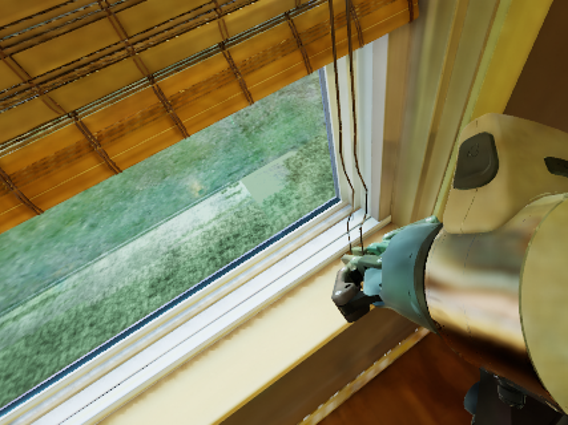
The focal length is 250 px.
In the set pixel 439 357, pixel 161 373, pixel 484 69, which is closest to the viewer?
pixel 484 69

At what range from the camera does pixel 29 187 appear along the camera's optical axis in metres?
0.150

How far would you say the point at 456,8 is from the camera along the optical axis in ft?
0.594

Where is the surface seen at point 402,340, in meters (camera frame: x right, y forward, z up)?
(0.515, 1.061, -0.555)

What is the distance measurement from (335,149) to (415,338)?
114.7 centimetres

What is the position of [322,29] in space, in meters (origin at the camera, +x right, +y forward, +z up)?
(0.029, 0.181, 0.134)

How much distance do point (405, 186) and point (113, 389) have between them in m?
0.495

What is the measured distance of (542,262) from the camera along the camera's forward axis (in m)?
0.079

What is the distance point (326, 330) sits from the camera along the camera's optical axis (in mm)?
344

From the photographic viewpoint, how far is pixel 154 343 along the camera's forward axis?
0.376 metres

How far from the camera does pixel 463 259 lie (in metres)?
0.106

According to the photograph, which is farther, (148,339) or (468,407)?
(148,339)

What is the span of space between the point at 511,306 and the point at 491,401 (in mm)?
92

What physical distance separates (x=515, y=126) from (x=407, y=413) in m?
1.274

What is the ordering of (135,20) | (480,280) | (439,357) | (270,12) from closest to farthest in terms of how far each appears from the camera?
(480,280) < (135,20) < (270,12) < (439,357)

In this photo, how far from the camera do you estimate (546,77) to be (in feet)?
0.885

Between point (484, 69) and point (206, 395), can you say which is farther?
point (206, 395)

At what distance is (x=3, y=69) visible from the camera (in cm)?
11.5

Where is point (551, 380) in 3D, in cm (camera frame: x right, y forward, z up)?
(8.5, 7.7, -5.3)

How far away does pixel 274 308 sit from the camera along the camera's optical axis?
382mm

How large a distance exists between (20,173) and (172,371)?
33.3cm

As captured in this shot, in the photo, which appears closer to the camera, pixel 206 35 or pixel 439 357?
pixel 206 35

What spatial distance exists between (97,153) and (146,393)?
36.2 centimetres
